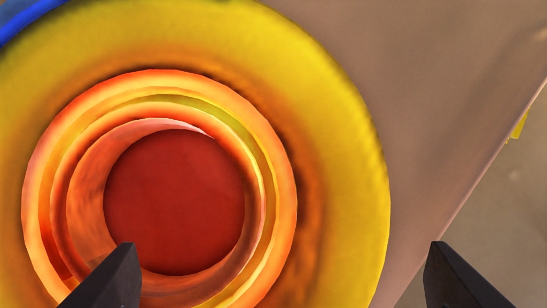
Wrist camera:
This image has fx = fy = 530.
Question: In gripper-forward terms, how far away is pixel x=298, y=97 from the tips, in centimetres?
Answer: Roughly 4.1 centimetres.

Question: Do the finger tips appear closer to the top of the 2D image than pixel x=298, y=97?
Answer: No.

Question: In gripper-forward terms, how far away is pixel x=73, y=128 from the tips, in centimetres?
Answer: Roughly 3.6 centimetres.

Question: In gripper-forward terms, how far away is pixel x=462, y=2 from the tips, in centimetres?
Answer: Roughly 11.0 centimetres.

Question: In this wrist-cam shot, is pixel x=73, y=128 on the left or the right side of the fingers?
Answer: Left.

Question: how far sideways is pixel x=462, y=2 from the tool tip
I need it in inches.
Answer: 2.8 inches right.

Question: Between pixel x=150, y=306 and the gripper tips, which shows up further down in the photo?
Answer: Pixel x=150, y=306.

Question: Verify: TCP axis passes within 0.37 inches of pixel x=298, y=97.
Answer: No.

